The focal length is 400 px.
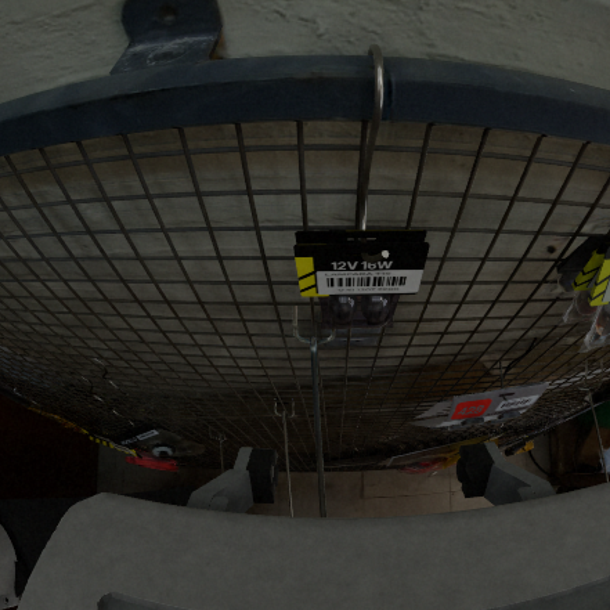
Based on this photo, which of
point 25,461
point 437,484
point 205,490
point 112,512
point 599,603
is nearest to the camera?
point 599,603

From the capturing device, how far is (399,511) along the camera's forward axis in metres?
1.349

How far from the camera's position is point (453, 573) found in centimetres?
8.2

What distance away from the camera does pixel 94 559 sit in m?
0.085

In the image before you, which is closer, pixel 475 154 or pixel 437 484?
pixel 475 154

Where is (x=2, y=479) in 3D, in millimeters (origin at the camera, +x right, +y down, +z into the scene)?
(-929, 544, 901)

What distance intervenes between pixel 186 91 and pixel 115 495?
0.138 m

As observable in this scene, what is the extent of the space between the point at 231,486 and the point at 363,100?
144 mm

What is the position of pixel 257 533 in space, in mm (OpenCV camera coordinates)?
(-14, 65, 101)

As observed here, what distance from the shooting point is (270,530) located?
102mm

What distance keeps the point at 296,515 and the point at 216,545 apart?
1469 millimetres

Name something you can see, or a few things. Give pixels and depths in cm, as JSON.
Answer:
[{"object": "packet", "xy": [358, 280], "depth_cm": 18.5}, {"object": "grey wire grid rack", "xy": [195, 85], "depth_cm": 11.8}]

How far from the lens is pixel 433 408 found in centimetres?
45.8

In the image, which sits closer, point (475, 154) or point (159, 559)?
point (159, 559)

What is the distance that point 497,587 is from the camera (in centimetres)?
7.5

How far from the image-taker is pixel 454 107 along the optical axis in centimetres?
12.2

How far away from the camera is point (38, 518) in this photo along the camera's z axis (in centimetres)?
53.7

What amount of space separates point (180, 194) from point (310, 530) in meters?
0.147
